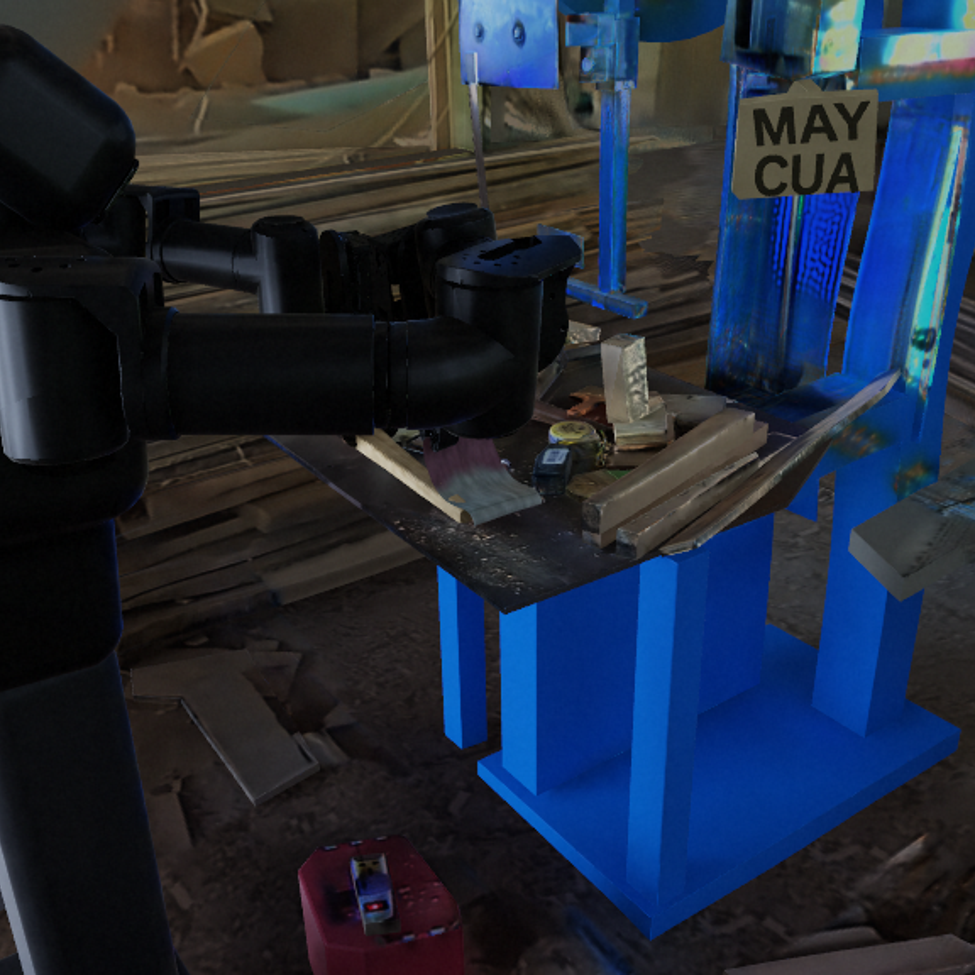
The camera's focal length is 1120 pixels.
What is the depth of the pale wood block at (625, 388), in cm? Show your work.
Physical size: about 12.1 cm
Endpoints: (621, 333), (628, 423)
Size in pixels = sqrt((628 - 621)^2 + (423 - 333)^2) = 90 px
Depth = focal length * physical size / size in pixels = 1120 * 12.1 / 90 = 150.6 cm
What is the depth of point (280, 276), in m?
1.266
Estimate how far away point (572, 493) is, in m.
1.435
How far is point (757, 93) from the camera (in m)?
1.531
